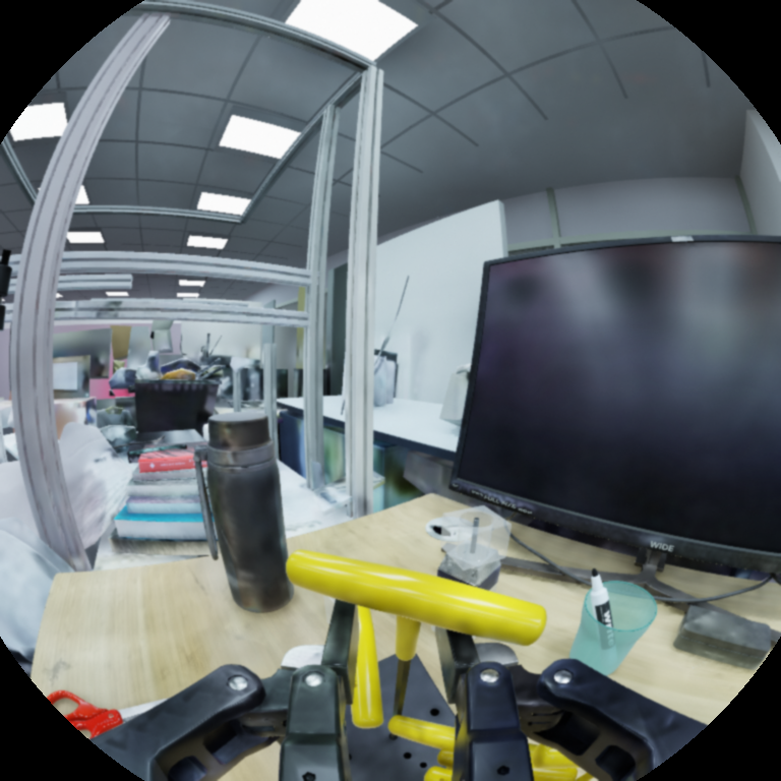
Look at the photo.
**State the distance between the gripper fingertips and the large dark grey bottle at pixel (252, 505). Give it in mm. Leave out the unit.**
232

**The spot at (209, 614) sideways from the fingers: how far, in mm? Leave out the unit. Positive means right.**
-215

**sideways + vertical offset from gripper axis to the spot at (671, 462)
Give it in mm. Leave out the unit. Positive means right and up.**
(347, -10)

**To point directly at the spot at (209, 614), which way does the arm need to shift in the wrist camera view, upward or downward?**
down

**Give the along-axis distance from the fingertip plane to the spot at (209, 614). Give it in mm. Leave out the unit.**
165

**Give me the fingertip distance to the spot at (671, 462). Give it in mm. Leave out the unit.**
392

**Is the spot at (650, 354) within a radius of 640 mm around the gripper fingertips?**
yes

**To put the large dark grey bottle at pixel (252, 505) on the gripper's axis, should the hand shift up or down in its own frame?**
down

